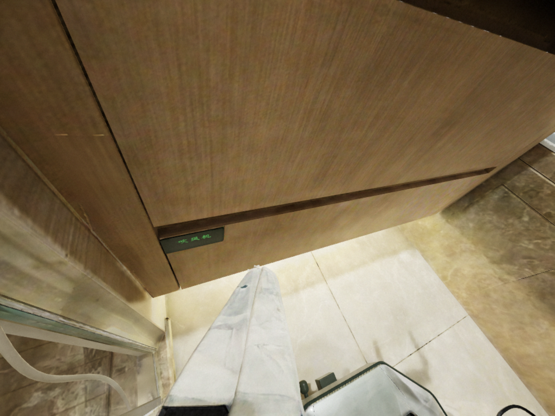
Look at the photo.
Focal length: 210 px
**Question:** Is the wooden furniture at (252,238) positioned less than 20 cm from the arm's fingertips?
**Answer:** no

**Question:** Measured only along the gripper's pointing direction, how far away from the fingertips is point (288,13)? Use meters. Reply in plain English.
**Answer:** In the pointing direction, the distance still to close between the jaws and point (288,13) is 0.100 m.

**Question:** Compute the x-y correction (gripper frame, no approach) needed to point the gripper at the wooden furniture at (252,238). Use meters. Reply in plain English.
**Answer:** To center the wooden furniture at (252,238) on the tool axis, the gripper moves 0.044 m left and 0.135 m down.

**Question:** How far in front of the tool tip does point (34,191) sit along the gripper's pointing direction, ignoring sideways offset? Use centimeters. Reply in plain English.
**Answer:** Depth-wise, along the approach, point (34,191) lies in front of the fingers by 7.8 cm.

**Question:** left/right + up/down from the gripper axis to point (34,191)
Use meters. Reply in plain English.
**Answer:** The alignment correction needed for point (34,191) in the gripper frame is 0.202 m left and 0.027 m up.

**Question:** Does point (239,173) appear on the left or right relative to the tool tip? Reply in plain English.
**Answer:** To reach point (239,173), the hand has to go left.

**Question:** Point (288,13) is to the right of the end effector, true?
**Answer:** yes

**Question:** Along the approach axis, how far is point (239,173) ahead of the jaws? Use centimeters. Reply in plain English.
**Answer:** The fingertips would draw level with point (239,173) after a forward move of 17.7 cm.

